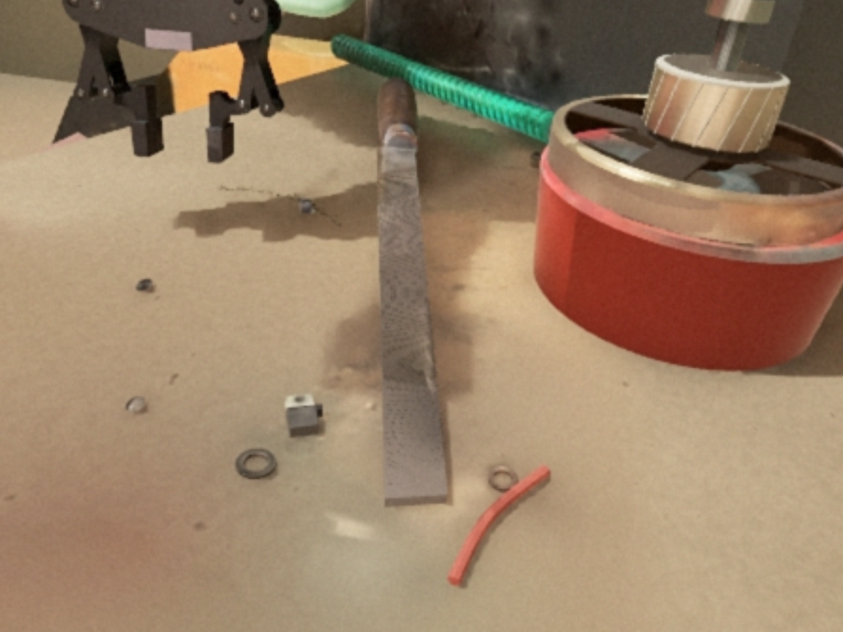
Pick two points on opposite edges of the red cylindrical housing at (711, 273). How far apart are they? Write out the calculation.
Physical size ≈ 12.9 cm
Edges: (534, 241), (836, 296)
Size in the image = √((836 − 534)² + (296 − 241)²) = 307 px
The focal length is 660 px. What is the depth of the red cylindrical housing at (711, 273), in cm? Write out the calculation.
Distance = focal length × physical size / size in the image = 660 × 12.9 / 307 = 27.7 cm
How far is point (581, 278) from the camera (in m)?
0.29
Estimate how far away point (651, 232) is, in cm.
25.7
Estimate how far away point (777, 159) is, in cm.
28.7
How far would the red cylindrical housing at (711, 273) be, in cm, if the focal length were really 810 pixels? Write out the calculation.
Distance = focal length × physical size / size in the image = 810 × 12.9 / 307 = 34.0 cm
